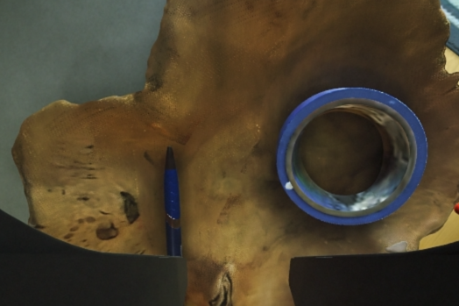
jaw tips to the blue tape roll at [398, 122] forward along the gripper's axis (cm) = 7.9
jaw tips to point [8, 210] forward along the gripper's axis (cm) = 9.9
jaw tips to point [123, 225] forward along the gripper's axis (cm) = 7.5
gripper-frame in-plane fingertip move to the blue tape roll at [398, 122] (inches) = right by 4.1, up by 1.6
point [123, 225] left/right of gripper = left
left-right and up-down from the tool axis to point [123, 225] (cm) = left by 7.8, down by 3.4
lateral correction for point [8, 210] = left
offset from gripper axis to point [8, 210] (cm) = left by 18.1, down by 3.7
